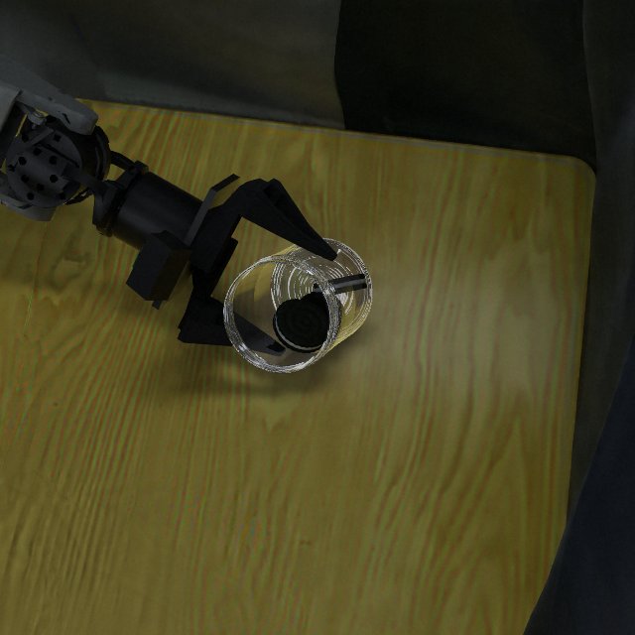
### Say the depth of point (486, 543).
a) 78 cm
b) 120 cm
b

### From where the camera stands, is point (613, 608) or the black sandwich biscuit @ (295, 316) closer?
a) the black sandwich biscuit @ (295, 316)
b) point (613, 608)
b

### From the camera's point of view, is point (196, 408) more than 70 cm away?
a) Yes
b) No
a

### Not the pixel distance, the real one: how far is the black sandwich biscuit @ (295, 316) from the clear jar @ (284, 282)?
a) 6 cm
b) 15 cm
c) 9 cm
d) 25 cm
a

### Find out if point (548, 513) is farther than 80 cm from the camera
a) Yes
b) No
a

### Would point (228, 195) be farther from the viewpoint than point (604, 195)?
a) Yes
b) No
a

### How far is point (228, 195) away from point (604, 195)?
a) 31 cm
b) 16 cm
a

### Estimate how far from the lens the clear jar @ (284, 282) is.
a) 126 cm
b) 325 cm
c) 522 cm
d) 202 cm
a

